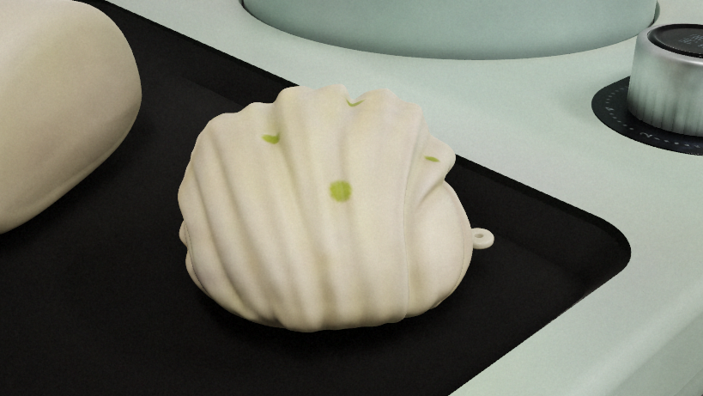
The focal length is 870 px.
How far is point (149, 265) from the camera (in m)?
0.173
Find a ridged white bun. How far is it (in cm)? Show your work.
Location: (329, 196)
Opposite edges: (183, 220), (456, 195)
Apparent size = √((456 − 183)² + (220 − 195)²) = 274 px
Physical size ≈ 4.7 cm
Distance from the camera = focal length × physical size ÷ apparent size = 870 × 4.7 ÷ 274 = 14.9 cm
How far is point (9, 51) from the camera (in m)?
0.163
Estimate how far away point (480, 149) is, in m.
0.202
